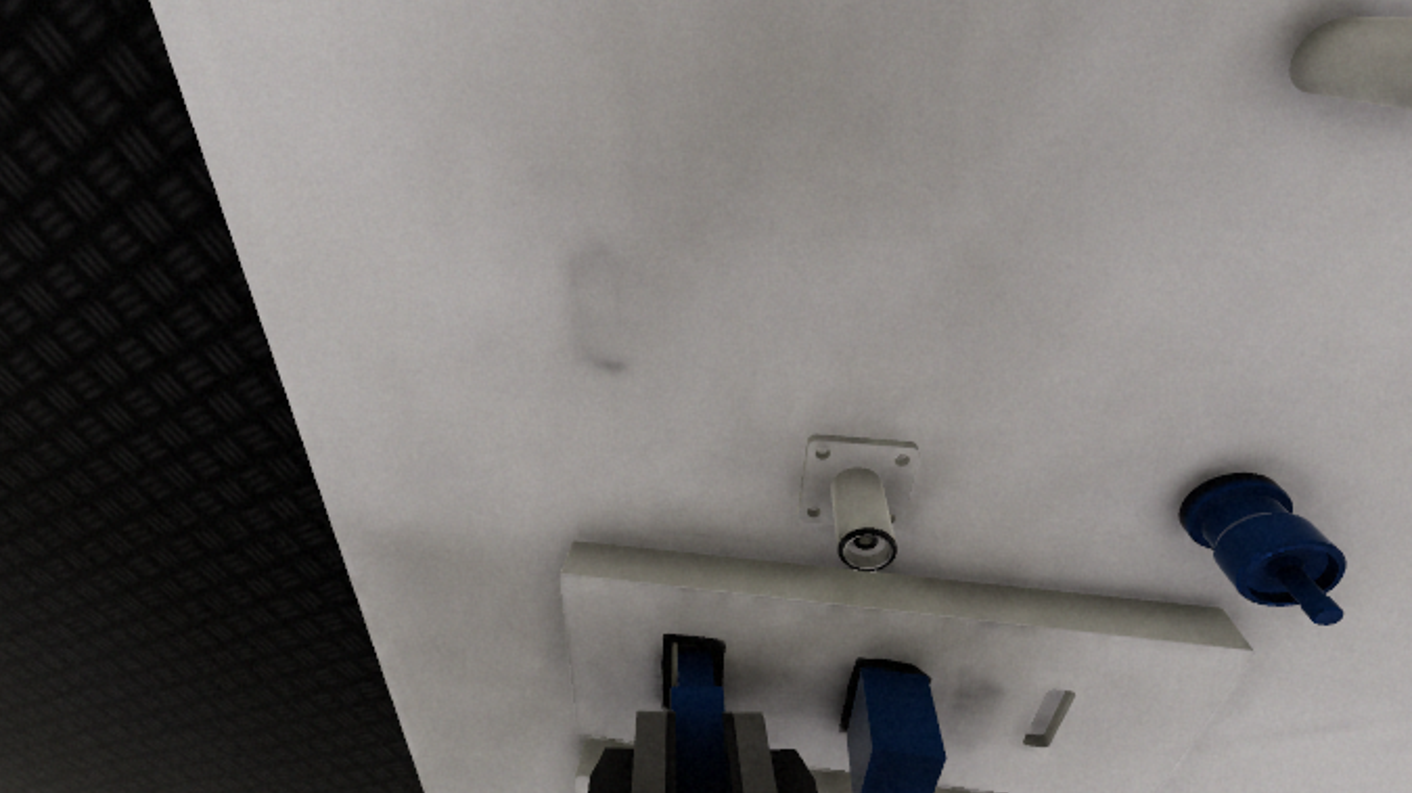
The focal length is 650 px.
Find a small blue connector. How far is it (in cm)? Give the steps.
Location: (1241, 534)
Edges: (1233, 585), (1305, 519)
Apparent size = √((1305 − 1233)² + (585 − 519)²) = 98 px
Real size ≈ 1.3 cm
Distance from the camera = focal length × real size ÷ apparent size = 650 × 1.3 ÷ 98 = 8.6 cm
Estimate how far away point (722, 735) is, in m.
0.109
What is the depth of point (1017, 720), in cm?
12.0
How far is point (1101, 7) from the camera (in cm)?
7.2
